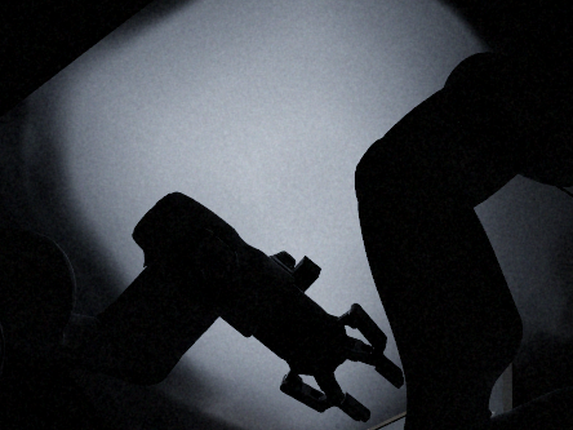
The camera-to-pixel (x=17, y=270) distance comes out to 6 ft.
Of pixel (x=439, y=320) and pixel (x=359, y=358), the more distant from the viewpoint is pixel (x=359, y=358).
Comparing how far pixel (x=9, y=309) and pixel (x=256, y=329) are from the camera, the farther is pixel (x=256, y=329).
